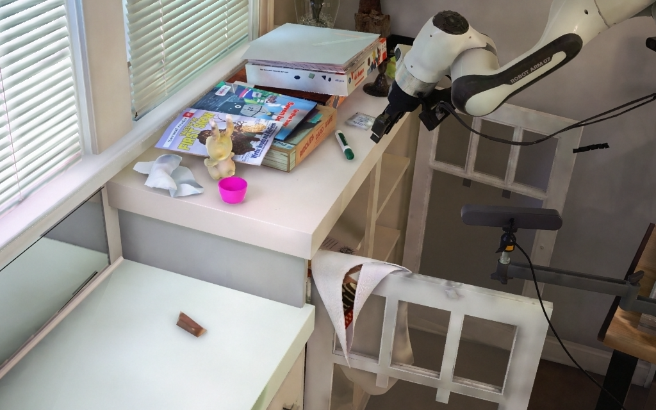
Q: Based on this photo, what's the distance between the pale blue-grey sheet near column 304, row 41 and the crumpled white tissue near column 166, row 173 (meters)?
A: ~0.61 m
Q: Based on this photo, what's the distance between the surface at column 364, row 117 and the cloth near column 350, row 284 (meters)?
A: ~0.50 m
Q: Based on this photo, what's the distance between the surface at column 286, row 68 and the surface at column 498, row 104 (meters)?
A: ~0.57 m
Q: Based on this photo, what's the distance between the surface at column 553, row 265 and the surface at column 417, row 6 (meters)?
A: ~0.97 m
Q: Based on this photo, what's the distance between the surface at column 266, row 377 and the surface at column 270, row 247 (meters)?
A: ~0.25 m
